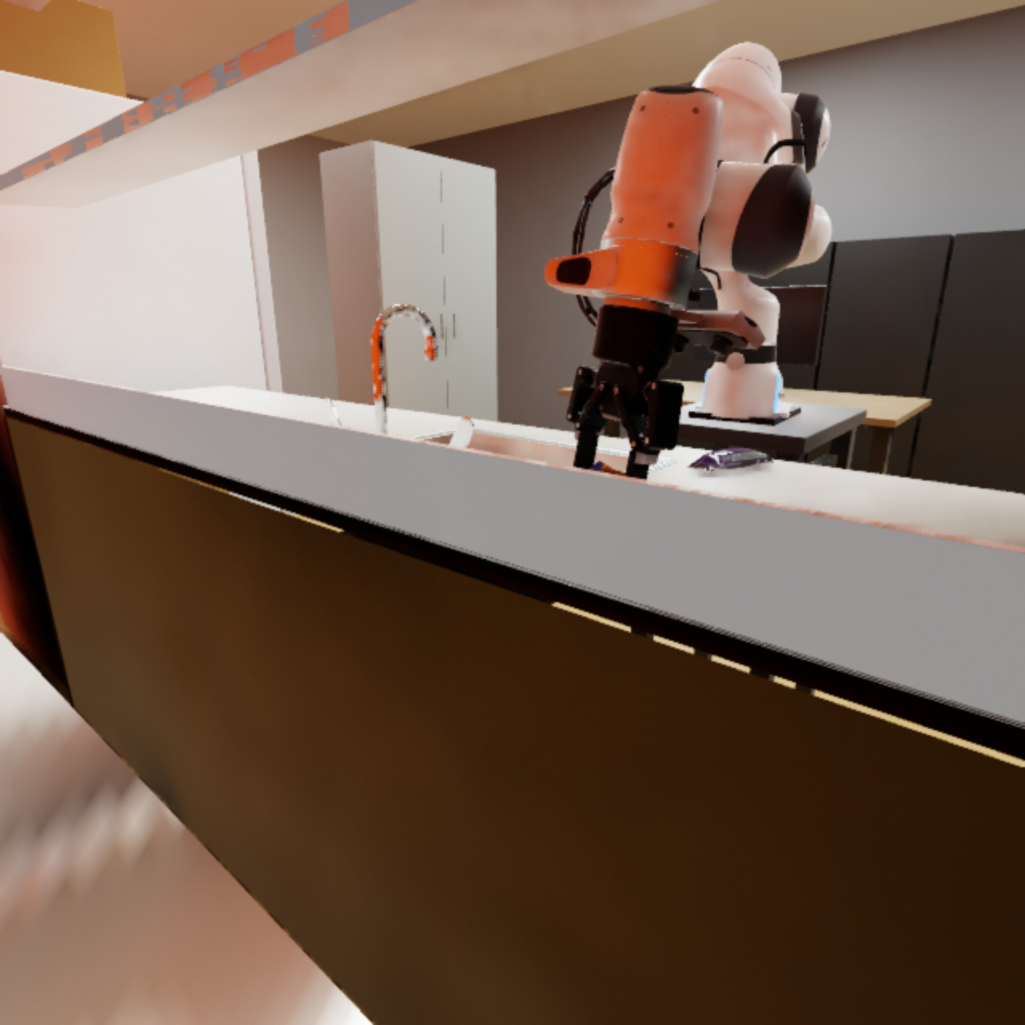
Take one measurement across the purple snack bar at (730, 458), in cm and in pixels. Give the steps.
True span ~ 11.4 cm
Edge pixels: (691, 463), (765, 454)
Apparent span = sqrt((765 - 691)**2 + (463 - 454)**2) = 75 px
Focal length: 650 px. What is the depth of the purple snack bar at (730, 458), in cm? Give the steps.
Depth = focal length * true span / apparent span = 650 * 11.4 / 75 = 98.8 cm
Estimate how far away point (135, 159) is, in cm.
105.7
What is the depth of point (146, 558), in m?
1.237
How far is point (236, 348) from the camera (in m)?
2.063
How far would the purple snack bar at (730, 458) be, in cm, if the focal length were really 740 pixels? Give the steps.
Depth = focal length * true span / apparent span = 740 * 11.4 / 75 = 112.5 cm
